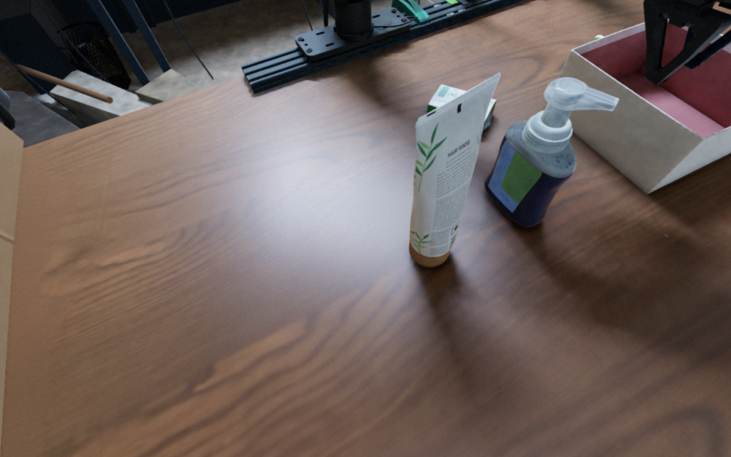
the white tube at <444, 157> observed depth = 0.26 m
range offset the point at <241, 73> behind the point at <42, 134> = 0.53 m
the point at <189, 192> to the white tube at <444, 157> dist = 0.36 m
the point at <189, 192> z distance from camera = 0.47 m
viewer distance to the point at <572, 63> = 0.46 m
